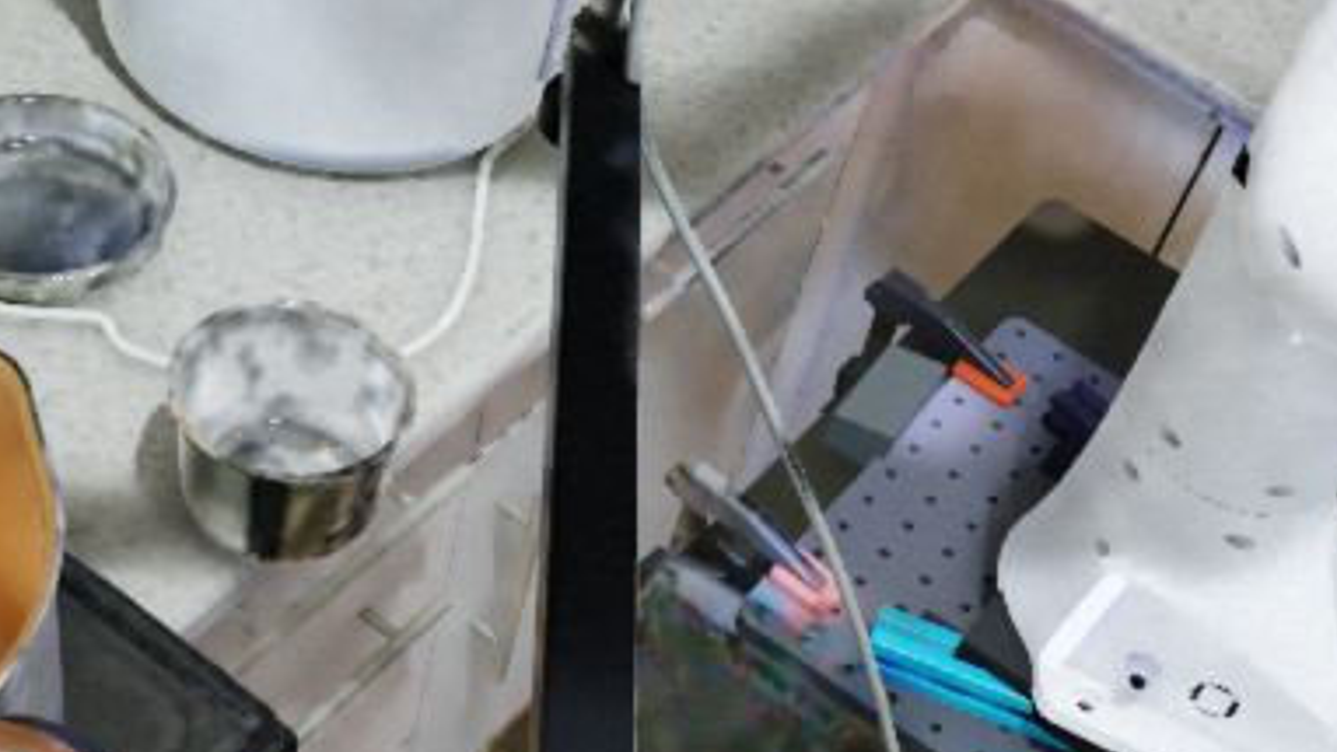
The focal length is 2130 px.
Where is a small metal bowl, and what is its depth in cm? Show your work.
Location: (288, 466)
Edges: (290, 298), (290, 563)
Span in the image = 563 - 298 = 265 px
Actual span ≈ 12.0 cm
Depth = focal length * actual span / span in the image = 2130 * 12.0 / 265 = 96.5 cm
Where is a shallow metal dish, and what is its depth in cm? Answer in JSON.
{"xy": [1, 180], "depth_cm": 107.8}
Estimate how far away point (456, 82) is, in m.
1.102
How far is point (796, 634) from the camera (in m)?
1.064
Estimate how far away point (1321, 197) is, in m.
0.759
